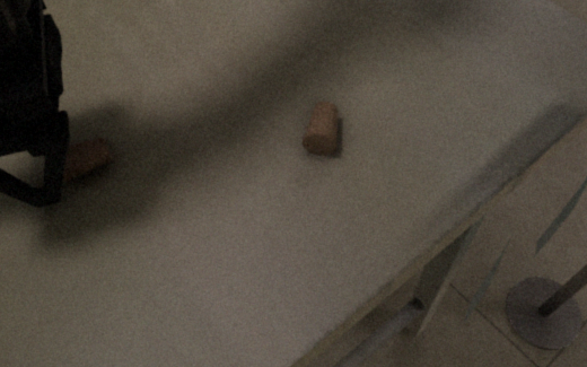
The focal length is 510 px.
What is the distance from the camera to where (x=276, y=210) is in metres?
0.329

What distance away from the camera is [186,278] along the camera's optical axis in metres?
0.312

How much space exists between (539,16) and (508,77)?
2.87 inches

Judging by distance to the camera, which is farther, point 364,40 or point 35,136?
point 364,40

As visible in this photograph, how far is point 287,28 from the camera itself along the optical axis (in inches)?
16.16

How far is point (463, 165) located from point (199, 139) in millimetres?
181

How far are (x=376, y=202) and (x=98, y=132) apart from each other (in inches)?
7.97

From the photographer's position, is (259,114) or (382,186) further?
(259,114)

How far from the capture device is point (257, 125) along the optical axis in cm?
36.4

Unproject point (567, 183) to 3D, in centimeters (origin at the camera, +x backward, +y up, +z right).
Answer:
(-113.9, 0.0, 61.8)

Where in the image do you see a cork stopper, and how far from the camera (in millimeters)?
(322, 115), 340 millimeters

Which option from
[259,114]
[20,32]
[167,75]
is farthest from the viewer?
[167,75]

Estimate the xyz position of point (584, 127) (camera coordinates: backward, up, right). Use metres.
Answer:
(-0.362, 0.041, 0.210)

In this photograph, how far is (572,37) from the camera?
38.4cm

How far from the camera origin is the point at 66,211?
1.119 feet

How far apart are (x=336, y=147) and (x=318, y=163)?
1.8cm

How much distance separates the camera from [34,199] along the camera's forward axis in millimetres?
321

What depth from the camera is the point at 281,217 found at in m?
0.327
